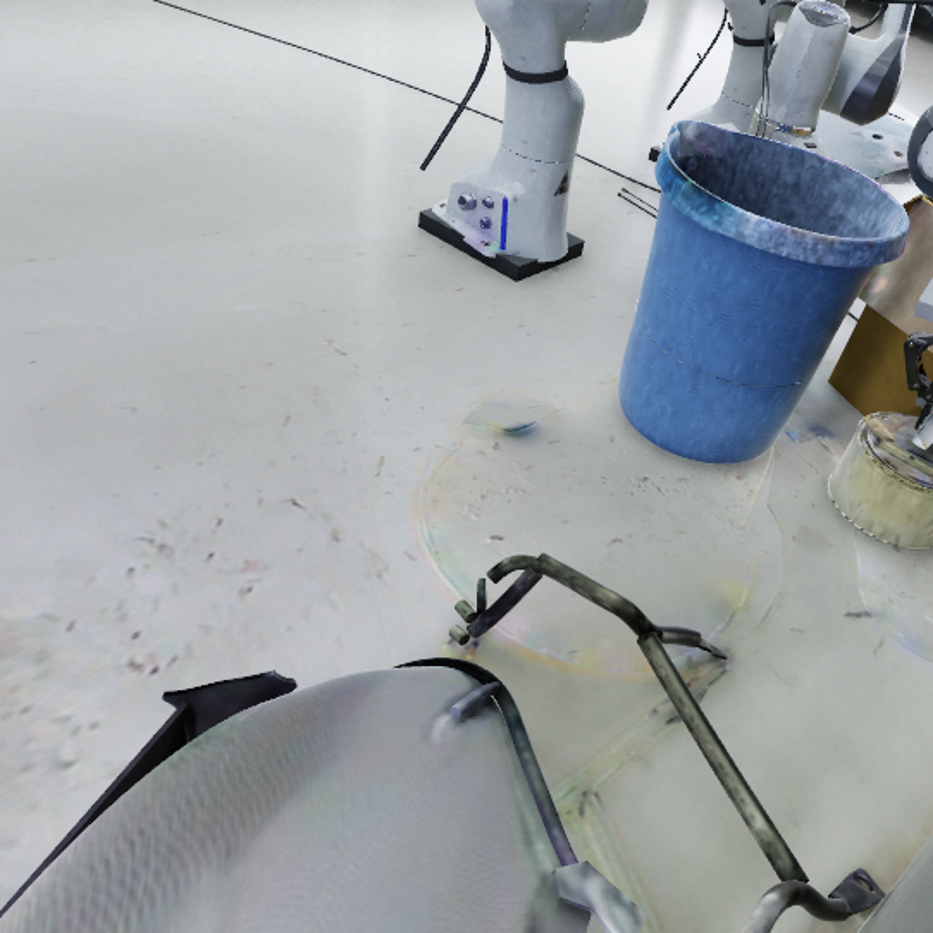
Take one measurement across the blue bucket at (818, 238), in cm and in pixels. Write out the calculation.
True span ≈ 39.1 cm
Edges: (713, 464), (795, 146)
Span in the image = sqrt((795 - 713)^2 + (464 - 146)^2) = 328 px
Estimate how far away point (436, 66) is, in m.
1.855
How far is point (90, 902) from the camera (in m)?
0.335
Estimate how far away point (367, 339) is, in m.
0.987
